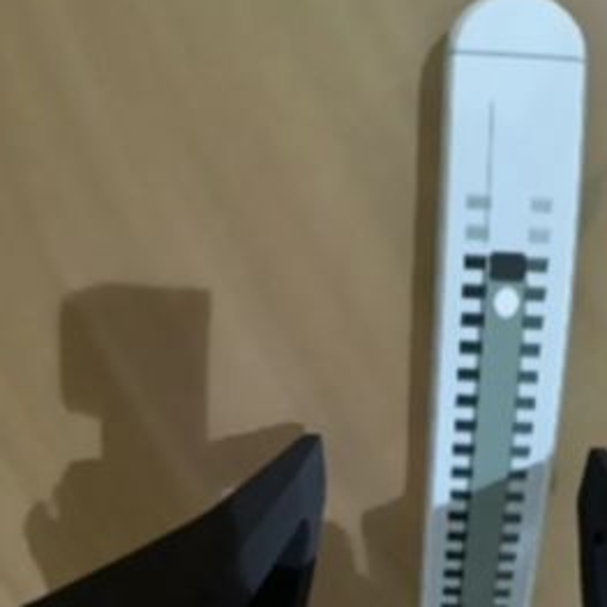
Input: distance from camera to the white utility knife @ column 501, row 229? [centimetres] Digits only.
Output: 9.3
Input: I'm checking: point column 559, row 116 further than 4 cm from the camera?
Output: Yes
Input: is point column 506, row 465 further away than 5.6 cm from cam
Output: Yes
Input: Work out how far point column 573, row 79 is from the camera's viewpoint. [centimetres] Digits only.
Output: 8.4
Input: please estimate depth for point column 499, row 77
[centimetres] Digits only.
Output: 8.7
